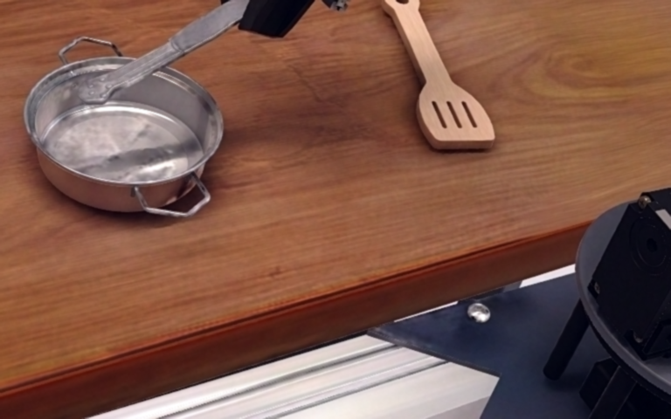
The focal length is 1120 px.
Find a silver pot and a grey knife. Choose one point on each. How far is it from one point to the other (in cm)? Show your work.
Silver pot: at (80, 154), depth: about 58.2 cm
Grey knife: at (197, 30), depth: about 55.8 cm
Gap across the image: about 8.8 cm
Depth gap = 58.2 - 55.8 = 2.4 cm
Total distance = sqrt(gap across the image^2 + depth gap^2) = sqrt(8.8^2 + 2.4^2) = 9.1 cm
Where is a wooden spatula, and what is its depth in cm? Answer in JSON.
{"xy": [471, 125], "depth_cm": 65.5}
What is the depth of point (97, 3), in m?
0.685
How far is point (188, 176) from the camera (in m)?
0.556
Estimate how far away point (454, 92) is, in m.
0.675
